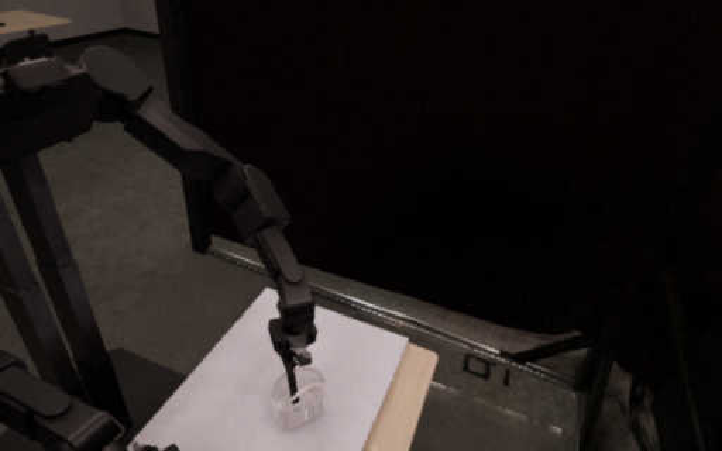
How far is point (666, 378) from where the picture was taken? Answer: About 2.0 meters
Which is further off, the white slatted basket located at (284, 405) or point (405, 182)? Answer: Point (405, 182)
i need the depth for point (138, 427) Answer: About 1.5 meters
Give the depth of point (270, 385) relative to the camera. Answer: About 1.2 meters
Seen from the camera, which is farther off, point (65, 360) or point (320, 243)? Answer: Point (320, 243)
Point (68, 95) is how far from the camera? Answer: About 0.8 meters
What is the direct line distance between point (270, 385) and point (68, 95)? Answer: About 0.8 meters
